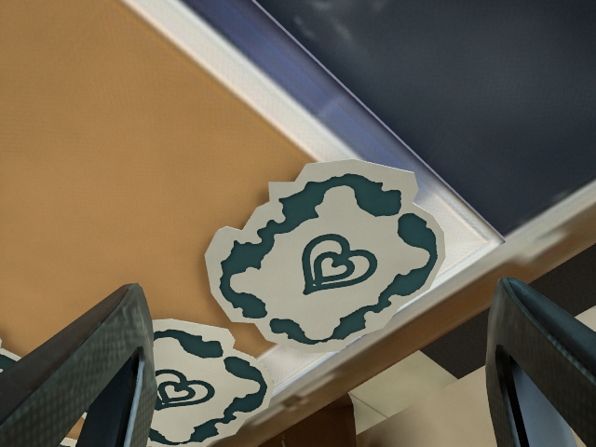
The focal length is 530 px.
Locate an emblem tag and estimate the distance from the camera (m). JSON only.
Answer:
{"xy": [355, 251], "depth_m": 0.131}

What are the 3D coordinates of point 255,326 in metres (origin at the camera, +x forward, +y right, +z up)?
(0.150, -0.012, -0.029)

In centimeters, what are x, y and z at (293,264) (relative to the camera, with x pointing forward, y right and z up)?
(13.3, -0.1, -1.0)

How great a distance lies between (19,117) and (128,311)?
5.2 centimetres

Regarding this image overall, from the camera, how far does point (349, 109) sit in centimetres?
11.1

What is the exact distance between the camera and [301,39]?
105 mm

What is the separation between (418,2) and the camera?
0.101 meters

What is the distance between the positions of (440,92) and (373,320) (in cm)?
6.5

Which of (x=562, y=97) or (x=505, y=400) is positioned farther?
(x=562, y=97)

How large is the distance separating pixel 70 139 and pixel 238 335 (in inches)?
2.80

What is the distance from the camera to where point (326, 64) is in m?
0.108

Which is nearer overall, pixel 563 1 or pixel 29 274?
pixel 563 1

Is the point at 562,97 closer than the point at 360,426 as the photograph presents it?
Yes

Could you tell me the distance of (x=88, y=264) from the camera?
0.449 feet

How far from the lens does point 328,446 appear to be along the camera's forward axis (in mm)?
1192

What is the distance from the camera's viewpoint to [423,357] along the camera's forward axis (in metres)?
1.158

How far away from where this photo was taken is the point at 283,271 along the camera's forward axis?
0.443 ft

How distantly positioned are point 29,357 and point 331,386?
0.113m
